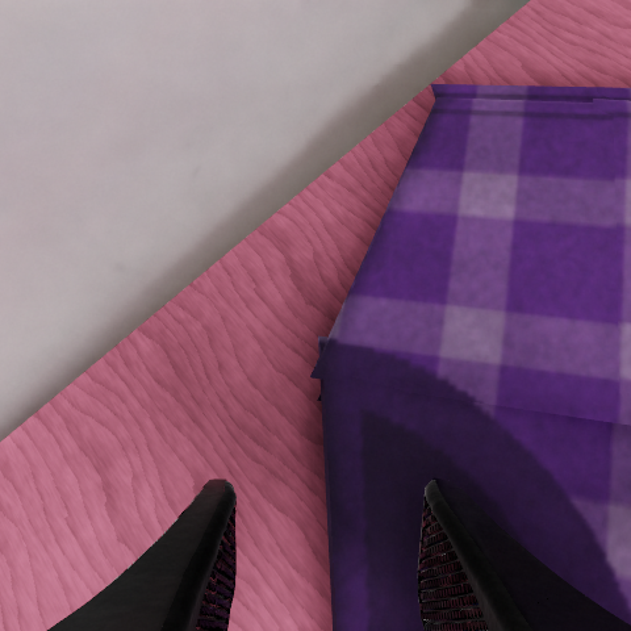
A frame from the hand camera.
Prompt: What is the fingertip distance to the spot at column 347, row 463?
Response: approximately 28mm

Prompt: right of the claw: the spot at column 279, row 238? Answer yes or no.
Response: no

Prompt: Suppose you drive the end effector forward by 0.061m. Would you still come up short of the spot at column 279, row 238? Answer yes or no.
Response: yes

